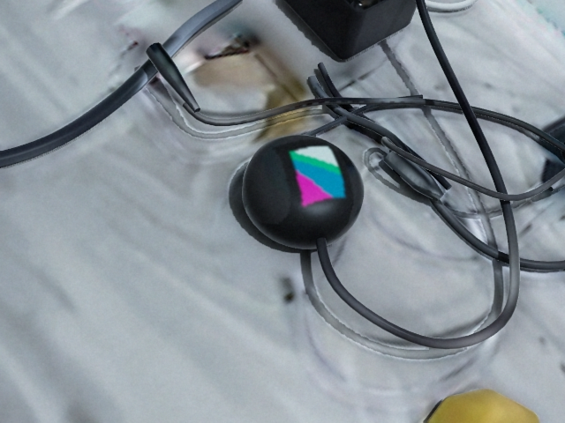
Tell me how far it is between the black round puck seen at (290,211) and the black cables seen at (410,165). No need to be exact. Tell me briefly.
Best guess: 0.08 m.

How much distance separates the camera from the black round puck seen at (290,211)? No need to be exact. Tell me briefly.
Looks like 0.38 m.

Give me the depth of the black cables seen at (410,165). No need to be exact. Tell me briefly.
I'd say 0.42 m.

